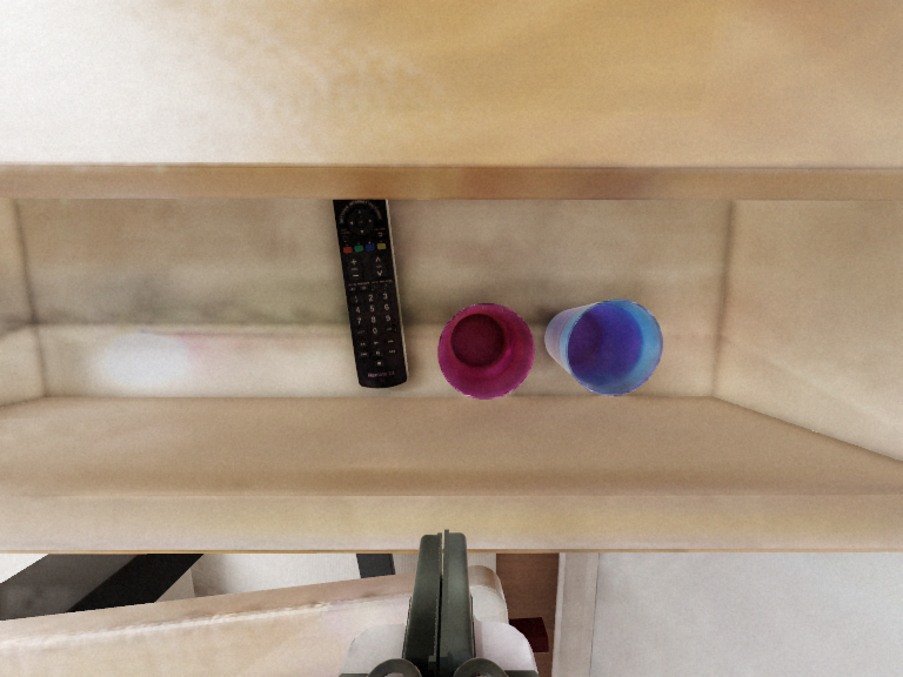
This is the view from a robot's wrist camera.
estimated depth of the magenta cup at (x=469, y=341) (cm): 30.1
estimated depth of point (x=415, y=234) (cm): 29.1
estimated depth of the blue cup at (x=594, y=336) (cm): 30.0
